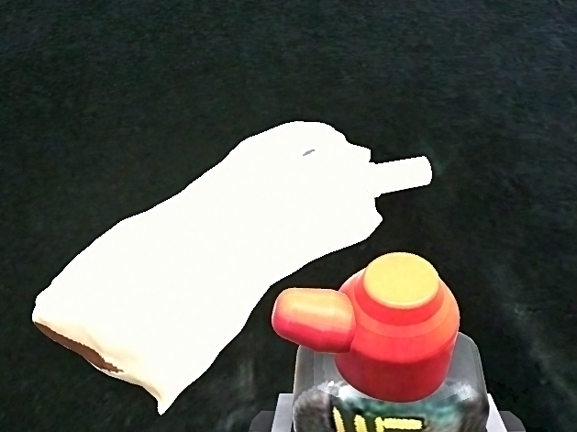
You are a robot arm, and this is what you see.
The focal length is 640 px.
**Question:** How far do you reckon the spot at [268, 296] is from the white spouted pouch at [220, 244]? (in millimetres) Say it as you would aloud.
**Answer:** thirty-six millimetres

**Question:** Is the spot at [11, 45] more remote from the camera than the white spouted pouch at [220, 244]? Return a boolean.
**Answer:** true

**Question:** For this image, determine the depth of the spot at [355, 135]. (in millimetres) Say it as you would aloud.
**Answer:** four hundred twenty-one millimetres

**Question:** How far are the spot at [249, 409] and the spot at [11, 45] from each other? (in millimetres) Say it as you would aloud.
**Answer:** three hundred ninety-one millimetres

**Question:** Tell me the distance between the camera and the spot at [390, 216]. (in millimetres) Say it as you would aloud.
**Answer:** three hundred sixty-two millimetres

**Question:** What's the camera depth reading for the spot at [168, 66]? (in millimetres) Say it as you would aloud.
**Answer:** four hundred ninety-nine millimetres

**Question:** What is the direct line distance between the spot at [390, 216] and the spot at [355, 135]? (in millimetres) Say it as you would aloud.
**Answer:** eighty millimetres

